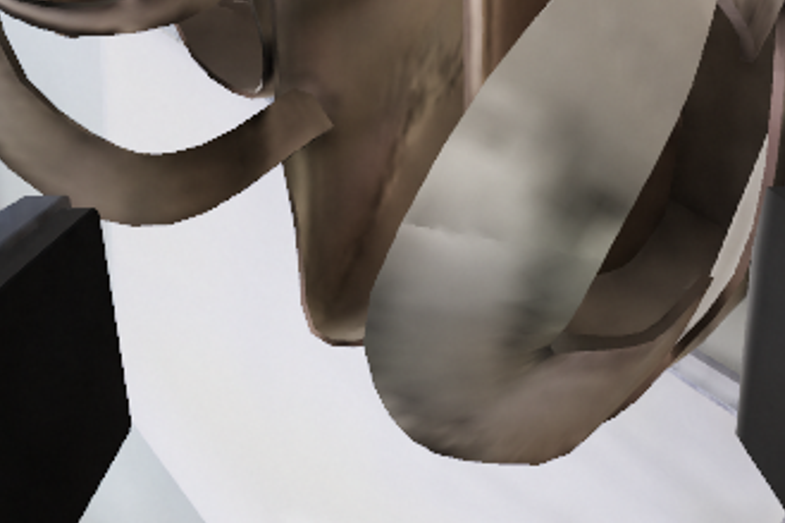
**Question:** is it lined up with the spot at pixel (371,120) within 0.03 meters or not
**Answer:** No.

**Question:** From the fingertips, how far forward (along the gripper axis) is the spot at pixel (371,120)? A rough figure will do. Tell me briefly.
**Answer:** Looks like 0.25 meters.

